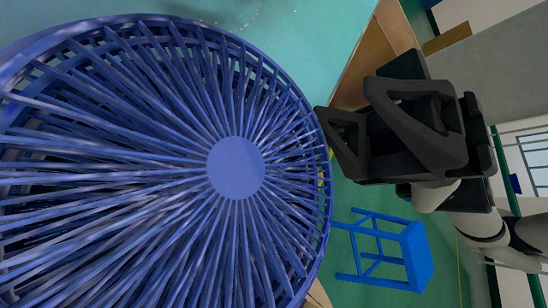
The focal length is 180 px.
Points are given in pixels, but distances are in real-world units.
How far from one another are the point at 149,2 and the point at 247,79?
8.4 cm

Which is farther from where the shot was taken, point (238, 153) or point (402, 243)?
point (402, 243)

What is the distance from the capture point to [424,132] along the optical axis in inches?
4.45

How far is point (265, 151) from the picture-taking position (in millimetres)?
98

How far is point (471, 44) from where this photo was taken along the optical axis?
1.078 ft

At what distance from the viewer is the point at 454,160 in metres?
0.114

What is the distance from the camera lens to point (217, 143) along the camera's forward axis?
79 millimetres

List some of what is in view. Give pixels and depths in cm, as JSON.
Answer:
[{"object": "stool", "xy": [424, 264], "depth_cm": 95.6}]

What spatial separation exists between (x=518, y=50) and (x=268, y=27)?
41.2 cm

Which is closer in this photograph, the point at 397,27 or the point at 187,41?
the point at 187,41

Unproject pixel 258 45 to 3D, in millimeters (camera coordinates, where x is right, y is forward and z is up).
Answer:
(-14, 167, 99)

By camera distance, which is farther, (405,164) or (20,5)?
(405,164)

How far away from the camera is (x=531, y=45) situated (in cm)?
28.3

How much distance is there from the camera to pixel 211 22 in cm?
14.2

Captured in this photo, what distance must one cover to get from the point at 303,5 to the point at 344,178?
1.386 metres

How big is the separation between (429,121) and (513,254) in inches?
16.64

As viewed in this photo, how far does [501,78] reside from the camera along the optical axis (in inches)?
12.21

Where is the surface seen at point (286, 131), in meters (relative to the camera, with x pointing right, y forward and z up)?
(0.007, 0.106, 0.013)
